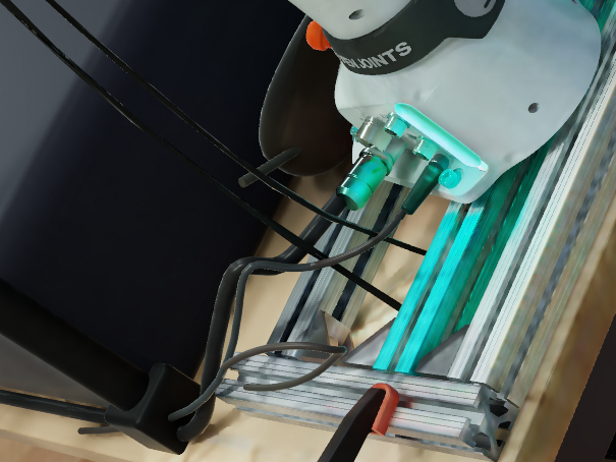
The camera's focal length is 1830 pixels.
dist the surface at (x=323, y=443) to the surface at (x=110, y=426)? 0.8 feet
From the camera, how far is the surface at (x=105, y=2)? 4.7 feet
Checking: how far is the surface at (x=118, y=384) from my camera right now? 4.6 feet
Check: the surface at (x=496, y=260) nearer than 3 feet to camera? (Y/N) N
